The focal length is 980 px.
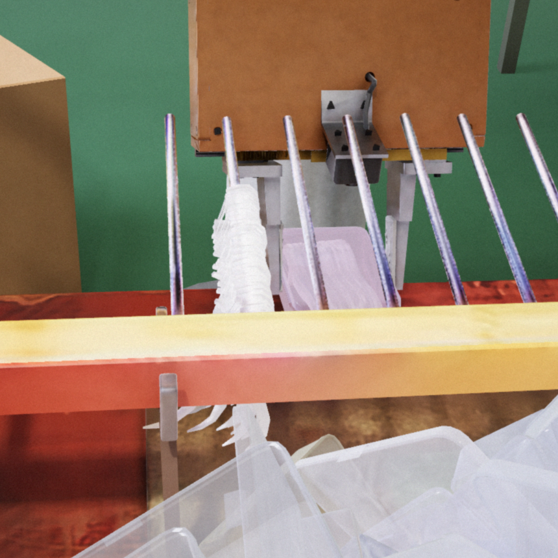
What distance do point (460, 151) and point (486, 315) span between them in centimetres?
21.2

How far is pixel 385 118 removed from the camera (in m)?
0.519

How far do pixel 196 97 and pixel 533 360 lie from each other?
9.09 inches

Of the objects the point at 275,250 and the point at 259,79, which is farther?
the point at 275,250

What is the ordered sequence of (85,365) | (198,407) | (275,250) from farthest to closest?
(275,250) > (198,407) > (85,365)

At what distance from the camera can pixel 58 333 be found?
1.139ft

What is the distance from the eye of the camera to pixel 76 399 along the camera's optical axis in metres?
0.355

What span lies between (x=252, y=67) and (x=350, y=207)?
57.8cm

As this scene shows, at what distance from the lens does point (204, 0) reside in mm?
490

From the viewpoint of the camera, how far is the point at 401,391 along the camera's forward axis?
373mm

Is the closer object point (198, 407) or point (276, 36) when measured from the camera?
point (198, 407)

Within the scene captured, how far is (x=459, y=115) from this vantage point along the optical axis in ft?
1.550

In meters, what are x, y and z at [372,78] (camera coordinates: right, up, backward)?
(0.048, 0.103, -0.506)

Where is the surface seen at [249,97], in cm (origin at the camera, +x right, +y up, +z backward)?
(-1.5, 9.3, -50.4)

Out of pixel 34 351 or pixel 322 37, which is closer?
pixel 34 351

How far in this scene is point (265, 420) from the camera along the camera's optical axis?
15.92 inches

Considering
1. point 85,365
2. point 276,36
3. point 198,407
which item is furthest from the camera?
point 276,36

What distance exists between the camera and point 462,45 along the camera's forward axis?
1.702 feet

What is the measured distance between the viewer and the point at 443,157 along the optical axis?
1.752 ft

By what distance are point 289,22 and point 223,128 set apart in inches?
3.25

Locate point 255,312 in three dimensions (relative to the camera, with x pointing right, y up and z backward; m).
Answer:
(-0.008, -0.012, -0.362)

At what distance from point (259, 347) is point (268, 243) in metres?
0.191

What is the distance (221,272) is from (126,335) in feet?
0.243
